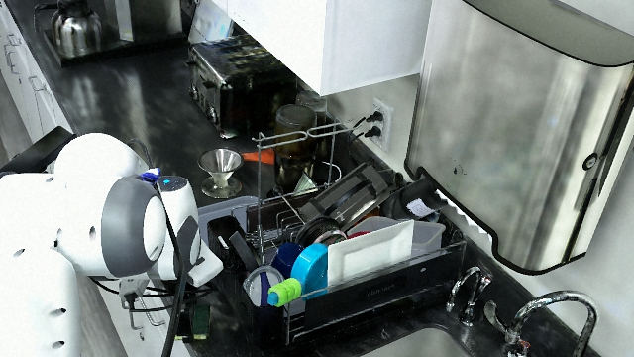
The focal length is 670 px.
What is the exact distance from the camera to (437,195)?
132.4 centimetres

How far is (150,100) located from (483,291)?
3.814 ft

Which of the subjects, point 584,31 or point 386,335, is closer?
point 584,31

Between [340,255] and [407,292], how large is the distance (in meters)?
0.197

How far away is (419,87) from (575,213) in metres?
0.338

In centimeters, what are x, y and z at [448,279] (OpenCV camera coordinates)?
(26.8, 20.5, 137.8)

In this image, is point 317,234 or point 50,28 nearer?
point 317,234

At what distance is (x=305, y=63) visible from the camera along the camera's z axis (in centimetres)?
121.6

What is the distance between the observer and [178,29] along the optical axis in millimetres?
2359

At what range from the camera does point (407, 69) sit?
127.6 cm

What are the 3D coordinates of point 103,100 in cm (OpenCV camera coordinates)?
(-64.4, -23.4, 203.4)

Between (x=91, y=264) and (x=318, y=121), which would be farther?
(x=318, y=121)

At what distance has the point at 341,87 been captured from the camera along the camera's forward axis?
3.981 feet

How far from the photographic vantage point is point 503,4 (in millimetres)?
988

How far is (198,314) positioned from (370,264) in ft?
1.184

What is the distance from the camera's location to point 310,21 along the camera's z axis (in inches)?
45.72

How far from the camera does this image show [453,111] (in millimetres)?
1076

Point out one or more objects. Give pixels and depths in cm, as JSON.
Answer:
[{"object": "steel coffee carafe", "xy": [76, 26], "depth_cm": 218.4}, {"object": "black dish rack", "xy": [406, 287], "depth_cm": 132.5}, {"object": "dark grey pitcher", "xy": [340, 199], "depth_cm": 134.1}, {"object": "metal cone", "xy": [226, 186], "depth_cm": 170.8}]
